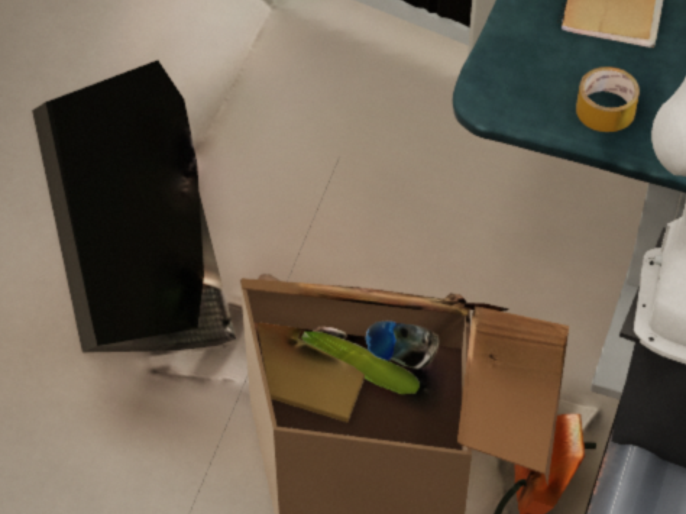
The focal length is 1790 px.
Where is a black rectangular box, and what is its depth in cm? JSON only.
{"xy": [161, 272], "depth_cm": 338.8}
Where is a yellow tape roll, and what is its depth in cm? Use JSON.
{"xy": [589, 110], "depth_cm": 269.6}
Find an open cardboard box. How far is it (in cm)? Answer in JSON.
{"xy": [382, 503], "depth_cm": 297.2}
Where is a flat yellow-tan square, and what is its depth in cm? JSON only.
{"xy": [319, 380], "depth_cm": 298.5}
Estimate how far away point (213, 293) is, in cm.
338.5
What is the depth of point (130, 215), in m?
3.461
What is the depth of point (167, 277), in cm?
338.3
